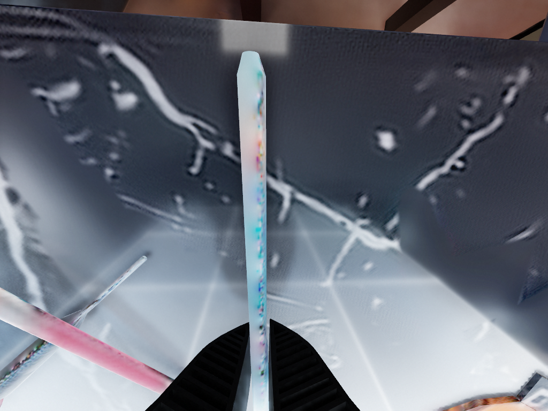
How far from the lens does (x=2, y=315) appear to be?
0.074 metres

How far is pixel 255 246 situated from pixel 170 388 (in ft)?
0.148

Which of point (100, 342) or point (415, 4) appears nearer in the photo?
point (100, 342)

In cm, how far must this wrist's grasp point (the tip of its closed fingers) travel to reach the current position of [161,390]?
5.9

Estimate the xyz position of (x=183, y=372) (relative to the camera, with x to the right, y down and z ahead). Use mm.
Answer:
(-27, 50, 62)

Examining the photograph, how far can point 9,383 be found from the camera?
9.0 centimetres

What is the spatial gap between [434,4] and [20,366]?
73.8cm

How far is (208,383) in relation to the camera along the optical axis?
0.200 feet

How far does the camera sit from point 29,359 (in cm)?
8.8

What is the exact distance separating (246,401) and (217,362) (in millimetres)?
24

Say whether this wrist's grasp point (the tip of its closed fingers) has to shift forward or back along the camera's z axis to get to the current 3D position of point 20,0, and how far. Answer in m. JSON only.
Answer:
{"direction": "forward", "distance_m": 0.244}

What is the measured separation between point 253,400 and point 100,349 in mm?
69

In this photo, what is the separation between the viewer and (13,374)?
0.089 meters

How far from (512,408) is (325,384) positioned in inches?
7.14

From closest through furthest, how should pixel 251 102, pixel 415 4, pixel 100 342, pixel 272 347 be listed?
pixel 251 102
pixel 272 347
pixel 100 342
pixel 415 4

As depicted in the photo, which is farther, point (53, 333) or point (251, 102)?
point (53, 333)

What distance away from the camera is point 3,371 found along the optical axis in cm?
9.0

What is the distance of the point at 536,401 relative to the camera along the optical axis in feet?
0.450

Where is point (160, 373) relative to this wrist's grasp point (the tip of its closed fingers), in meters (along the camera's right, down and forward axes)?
(-0.050, 0.023, 0.017)

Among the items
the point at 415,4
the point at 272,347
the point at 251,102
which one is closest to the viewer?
the point at 251,102

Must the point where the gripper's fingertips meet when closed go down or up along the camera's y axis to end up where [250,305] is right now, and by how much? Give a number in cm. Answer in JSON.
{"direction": "up", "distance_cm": 2.6}

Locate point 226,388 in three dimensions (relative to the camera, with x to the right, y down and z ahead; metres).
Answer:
(-0.014, 0.052, 0.058)

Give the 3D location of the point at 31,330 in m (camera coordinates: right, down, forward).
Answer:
(-0.091, 0.047, 0.077)

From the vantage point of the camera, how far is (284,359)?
0.066 meters

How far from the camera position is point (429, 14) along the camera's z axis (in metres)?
0.459
